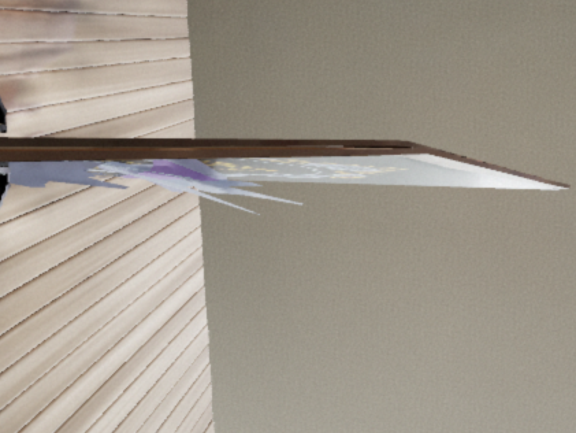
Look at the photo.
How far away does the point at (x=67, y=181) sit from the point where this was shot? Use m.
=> 0.278 meters
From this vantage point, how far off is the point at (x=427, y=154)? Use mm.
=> 305 millimeters
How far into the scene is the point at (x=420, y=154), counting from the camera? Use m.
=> 0.302 meters
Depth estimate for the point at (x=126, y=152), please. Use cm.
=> 20.2 centimeters
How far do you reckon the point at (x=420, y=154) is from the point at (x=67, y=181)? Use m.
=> 0.101 meters
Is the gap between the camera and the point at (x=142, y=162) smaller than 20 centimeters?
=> no
